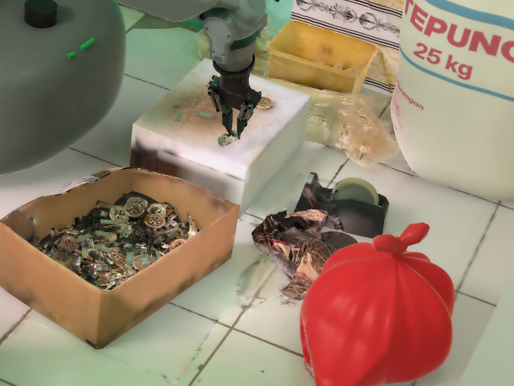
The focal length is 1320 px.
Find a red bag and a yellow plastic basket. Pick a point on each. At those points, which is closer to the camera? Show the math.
Red bag: pixel (407, 307), depth ≈ 204.3 cm
Yellow plastic basket: pixel (299, 49), depth ≈ 285.7 cm
Compare the depths: 204.3 < 285.7
Closer to the camera: red bag
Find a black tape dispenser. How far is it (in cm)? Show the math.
Location: (357, 216)
Opposite edges: (301, 193), (386, 221)
Size in pixels = √((386 - 301)² + (221 - 193)²) = 89 px
Actual size ≈ 16.1 cm
Distance from the camera = focal length × actual size / size in pixels = 1320 × 16.1 / 89 = 238.8 cm
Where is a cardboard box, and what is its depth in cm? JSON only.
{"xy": [26, 222], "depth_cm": 221.6}
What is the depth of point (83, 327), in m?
2.098
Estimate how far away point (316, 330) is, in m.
2.073
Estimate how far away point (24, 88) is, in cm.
228.0
